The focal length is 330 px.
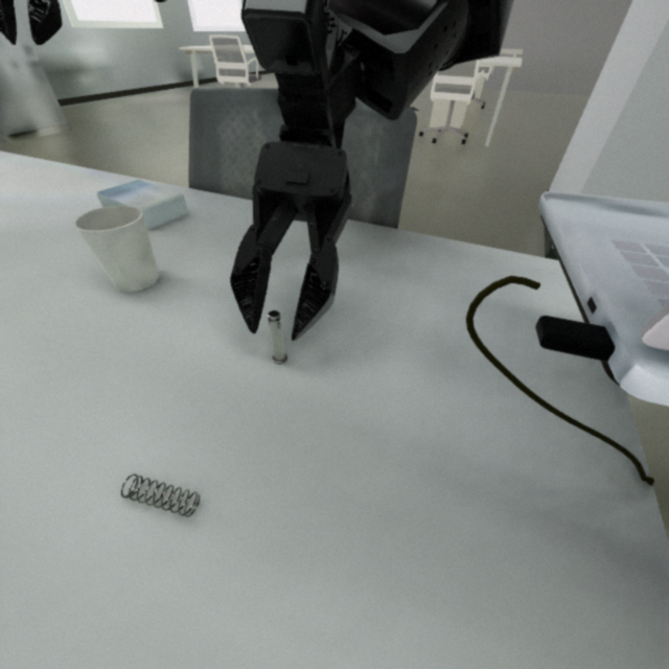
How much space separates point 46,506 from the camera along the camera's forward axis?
0.225 meters

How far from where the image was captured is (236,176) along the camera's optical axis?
0.639 m

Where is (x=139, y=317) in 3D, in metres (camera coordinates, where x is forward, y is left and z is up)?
(0.371, 0.218, 0.019)

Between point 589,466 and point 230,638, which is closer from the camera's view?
point 230,638

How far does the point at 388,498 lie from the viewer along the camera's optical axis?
233 mm

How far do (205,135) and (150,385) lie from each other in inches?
21.03

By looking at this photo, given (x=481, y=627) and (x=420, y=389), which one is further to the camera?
(x=420, y=389)

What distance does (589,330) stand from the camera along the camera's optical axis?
14.7 cm

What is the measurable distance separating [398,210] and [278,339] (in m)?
0.347

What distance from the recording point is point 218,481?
0.240 meters

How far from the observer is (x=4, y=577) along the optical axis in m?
0.196

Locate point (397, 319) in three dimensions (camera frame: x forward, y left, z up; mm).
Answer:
(376, -72, 17)

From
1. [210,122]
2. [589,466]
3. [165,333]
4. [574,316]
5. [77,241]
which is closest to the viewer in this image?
[589,466]

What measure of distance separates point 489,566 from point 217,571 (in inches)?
6.53

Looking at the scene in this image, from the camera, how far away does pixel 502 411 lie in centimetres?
28.8

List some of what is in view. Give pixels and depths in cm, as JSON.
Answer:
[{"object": "small white cup", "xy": [125, 227], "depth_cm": 35.5}, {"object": "pin", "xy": [276, 325], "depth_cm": 29.2}]

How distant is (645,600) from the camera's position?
19.4 centimetres

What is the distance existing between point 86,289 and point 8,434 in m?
0.203
